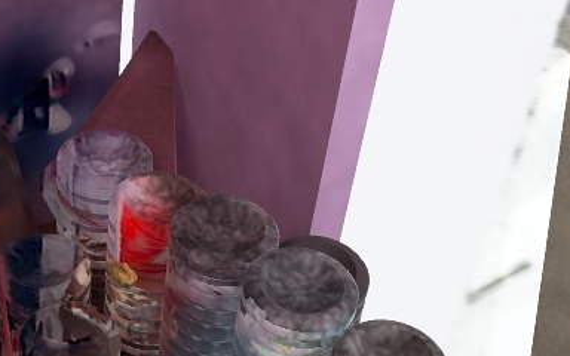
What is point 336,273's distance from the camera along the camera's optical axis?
128.0 cm

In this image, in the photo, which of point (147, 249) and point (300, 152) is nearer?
point (147, 249)

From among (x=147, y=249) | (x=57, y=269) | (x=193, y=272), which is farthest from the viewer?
(x=57, y=269)

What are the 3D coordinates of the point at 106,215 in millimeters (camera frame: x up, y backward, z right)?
(-52, -1531, -245)

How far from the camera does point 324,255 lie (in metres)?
1.30

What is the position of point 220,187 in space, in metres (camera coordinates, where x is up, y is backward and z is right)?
(-0.015, -1.771, -0.102)

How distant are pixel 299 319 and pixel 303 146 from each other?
1.208 feet

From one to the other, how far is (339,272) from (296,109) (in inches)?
12.38

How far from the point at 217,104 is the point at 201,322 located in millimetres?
451

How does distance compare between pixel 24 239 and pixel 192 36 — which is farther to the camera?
pixel 192 36

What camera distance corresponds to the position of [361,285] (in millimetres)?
1385

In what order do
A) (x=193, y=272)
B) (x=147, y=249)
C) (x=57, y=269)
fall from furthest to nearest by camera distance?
(x=57, y=269) → (x=147, y=249) → (x=193, y=272)

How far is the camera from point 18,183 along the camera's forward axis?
1755 mm

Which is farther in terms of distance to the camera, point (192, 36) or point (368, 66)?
point (192, 36)

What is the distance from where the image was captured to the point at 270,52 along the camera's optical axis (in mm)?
1533

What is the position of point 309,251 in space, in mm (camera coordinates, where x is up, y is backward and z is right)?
(-85, -1302, 28)

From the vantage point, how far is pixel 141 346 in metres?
1.54

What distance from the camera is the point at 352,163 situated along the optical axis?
1531mm

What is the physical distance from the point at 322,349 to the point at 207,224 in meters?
0.23

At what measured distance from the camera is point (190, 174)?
1.85 metres

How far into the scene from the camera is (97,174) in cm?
152.7

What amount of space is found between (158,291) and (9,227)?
335 mm

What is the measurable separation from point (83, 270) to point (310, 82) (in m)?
0.40
